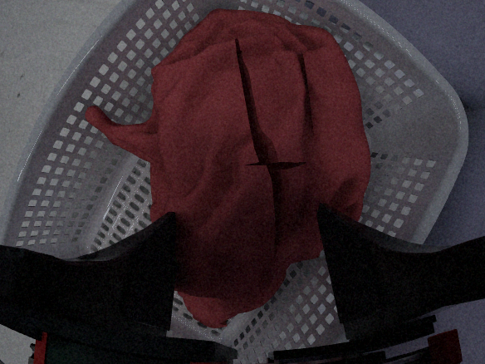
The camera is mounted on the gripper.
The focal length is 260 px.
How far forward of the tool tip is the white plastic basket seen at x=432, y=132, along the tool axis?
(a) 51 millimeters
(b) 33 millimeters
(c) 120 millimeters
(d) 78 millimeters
a
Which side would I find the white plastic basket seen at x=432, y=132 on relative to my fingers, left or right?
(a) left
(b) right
b
